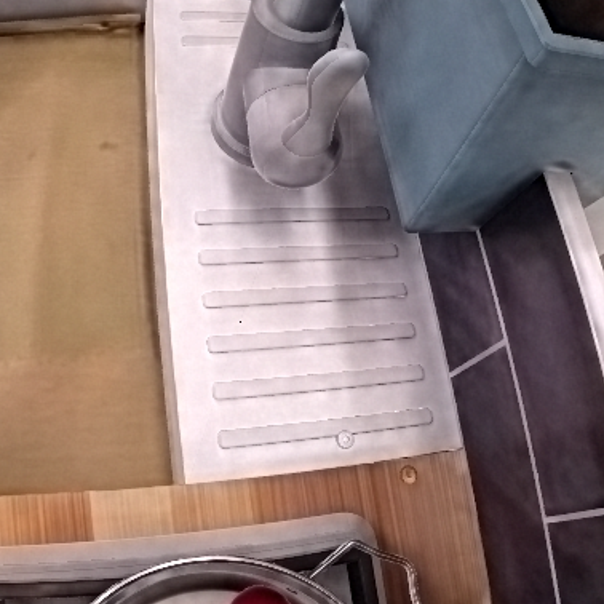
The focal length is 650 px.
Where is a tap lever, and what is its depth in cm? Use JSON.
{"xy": [290, 155], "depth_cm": 22.7}
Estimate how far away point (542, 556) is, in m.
0.202
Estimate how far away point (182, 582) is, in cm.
18.3
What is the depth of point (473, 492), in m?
0.249
